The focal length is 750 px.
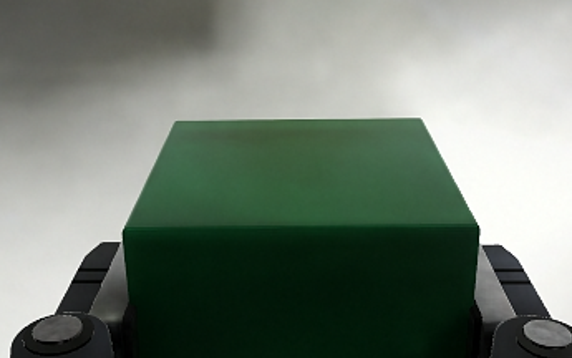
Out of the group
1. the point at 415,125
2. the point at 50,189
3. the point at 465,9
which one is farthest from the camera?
the point at 50,189

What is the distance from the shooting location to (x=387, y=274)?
104mm

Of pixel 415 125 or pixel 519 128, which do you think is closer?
pixel 415 125

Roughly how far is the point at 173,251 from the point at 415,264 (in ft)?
0.110

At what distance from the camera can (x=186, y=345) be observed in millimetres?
109

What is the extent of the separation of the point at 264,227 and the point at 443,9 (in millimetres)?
159

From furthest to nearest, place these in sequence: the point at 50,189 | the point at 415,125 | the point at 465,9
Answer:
the point at 50,189 → the point at 465,9 → the point at 415,125

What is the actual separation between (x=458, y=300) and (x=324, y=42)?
0.498 feet

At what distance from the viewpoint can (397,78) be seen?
0.248 m

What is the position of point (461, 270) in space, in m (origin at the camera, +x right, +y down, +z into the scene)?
(0.024, 0.013, 0.104)

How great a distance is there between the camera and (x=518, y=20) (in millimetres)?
240

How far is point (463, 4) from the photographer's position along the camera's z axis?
0.239m

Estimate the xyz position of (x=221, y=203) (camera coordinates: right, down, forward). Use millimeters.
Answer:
(-9, 4, 110)

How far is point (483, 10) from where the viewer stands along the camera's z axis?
0.239 meters

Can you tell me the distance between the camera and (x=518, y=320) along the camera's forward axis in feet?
0.321

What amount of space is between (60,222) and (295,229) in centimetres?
18.6

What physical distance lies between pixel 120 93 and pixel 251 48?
0.047 metres

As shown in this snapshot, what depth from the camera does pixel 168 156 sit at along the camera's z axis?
0.419 feet

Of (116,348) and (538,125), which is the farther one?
(538,125)

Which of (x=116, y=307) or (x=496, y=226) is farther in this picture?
(x=496, y=226)

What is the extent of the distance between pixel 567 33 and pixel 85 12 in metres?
0.156

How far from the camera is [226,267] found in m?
0.104

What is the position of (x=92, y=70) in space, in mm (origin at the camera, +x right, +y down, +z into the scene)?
(-65, -36, 249)
